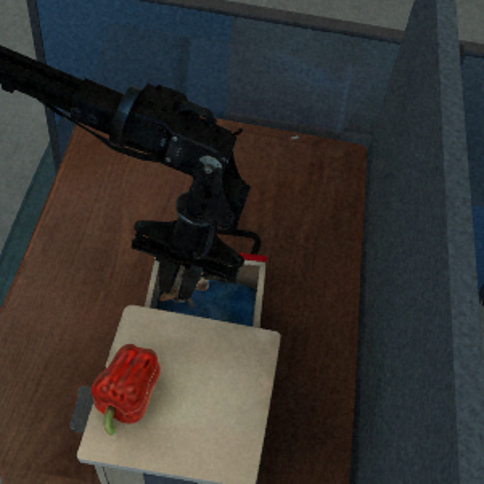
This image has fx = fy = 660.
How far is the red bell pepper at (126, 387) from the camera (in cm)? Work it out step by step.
True size ≈ 6.7 cm
Edge pixels: (104, 416), (155, 352)
Apparent size = sqrt((155 - 104)^2 + (416 - 352)^2) = 82 px
Distance = focal length * true size / apparent size = 660 * 6.7 / 82 = 53.9 cm
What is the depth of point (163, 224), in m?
0.61
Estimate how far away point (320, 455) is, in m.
0.68
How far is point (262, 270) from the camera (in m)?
0.69
